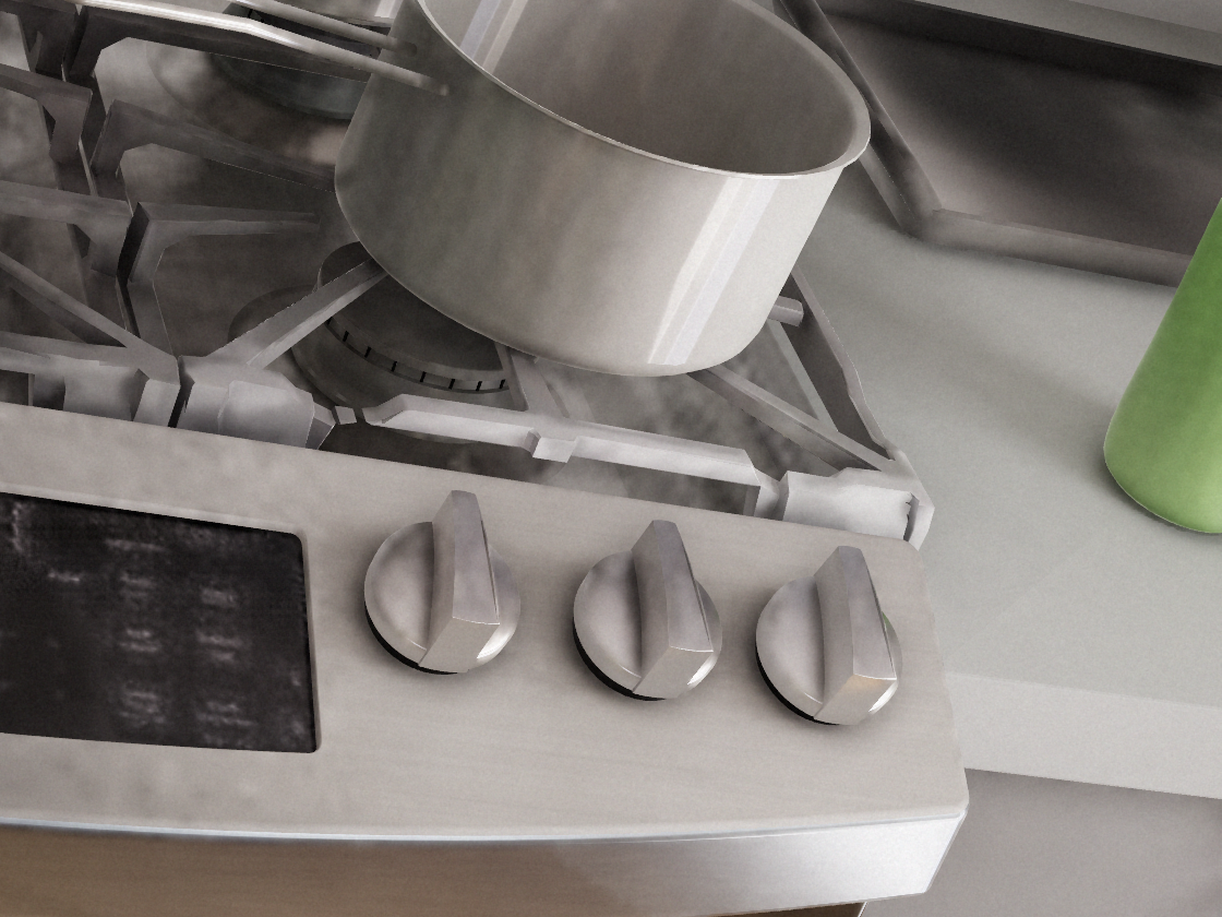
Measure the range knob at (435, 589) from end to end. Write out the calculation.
Physical size ≈ 5.2 cm
Edge pixels: (406, 526), (472, 667)
Size in the image = √((472 - 406)² + (667 - 526)²) = 156 px
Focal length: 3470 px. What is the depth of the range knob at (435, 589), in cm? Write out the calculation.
Depth = focal length · physical size / size in the image = 3470 · 5.2 / 156 = 115.7 cm
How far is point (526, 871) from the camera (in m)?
1.09
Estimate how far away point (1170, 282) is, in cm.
154.8
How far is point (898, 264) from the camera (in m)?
1.48
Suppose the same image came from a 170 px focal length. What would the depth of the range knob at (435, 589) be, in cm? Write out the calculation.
Depth = focal length · physical size / size in the image = 170 · 5.2 / 156 = 5.7 cm
